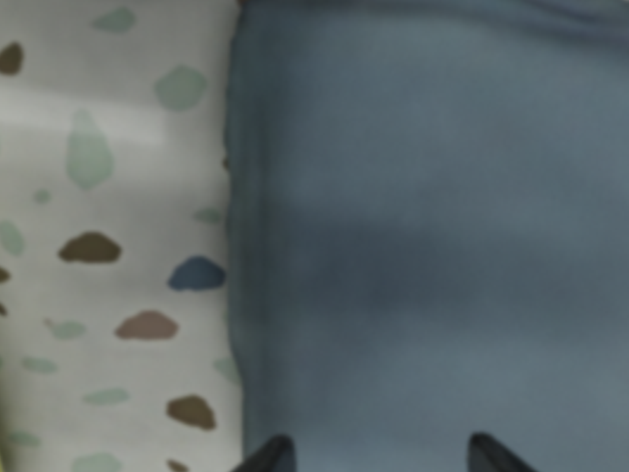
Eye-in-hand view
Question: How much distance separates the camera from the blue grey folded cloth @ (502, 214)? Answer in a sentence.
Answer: The distance from the camera to the blue grey folded cloth @ (502, 214) is 174 mm.

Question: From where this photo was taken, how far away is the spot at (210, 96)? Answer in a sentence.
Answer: The z-distance from the camera to the spot at (210, 96) is 169 mm.

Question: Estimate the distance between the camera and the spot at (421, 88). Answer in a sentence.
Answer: The spot at (421, 88) sits 161 mm from the camera.

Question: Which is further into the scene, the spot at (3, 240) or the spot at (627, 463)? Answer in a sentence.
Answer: Of the spot at (3, 240) and the spot at (627, 463), the more remote from the camera is the spot at (627, 463).

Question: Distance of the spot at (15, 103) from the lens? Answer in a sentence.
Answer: Along the camera's viewing axis, the spot at (15, 103) is 170 mm out.

